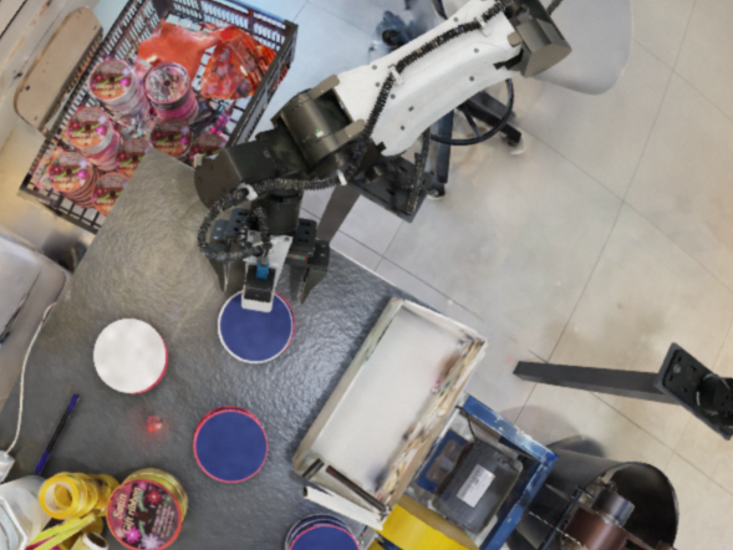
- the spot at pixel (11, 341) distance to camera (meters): 1.2
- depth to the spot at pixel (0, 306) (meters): 1.1
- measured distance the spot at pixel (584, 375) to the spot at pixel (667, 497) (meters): 0.4
